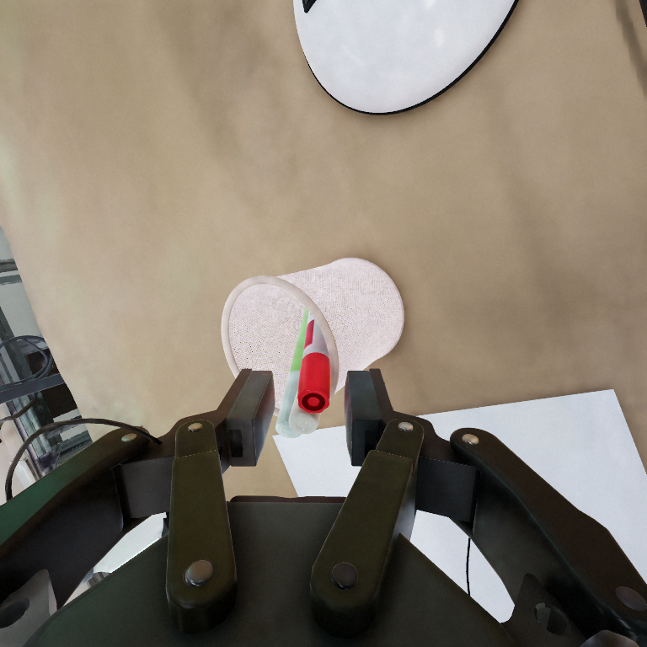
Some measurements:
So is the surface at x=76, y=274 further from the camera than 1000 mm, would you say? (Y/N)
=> N
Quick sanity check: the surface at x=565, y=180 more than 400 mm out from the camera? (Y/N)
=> N
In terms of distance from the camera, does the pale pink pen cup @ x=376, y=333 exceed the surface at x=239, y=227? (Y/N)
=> N
